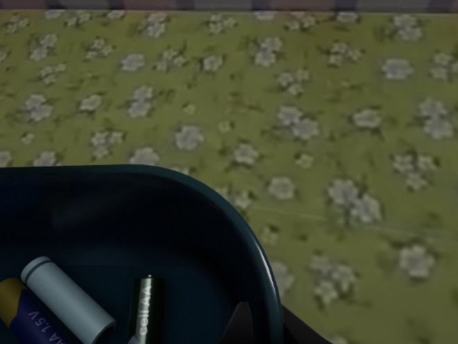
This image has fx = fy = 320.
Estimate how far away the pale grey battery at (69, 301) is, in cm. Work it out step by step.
True span: about 5.0 cm
Edge pixels: (30, 262), (107, 339)
Span in pixels = sqrt((107 - 30)^2 + (339 - 262)^2) = 109 px
Depth = focal length * true span / span in pixels = 320 * 5.0 / 109 = 14.7 cm
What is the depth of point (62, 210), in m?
0.13
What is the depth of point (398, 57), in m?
0.25
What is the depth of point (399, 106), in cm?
23.2
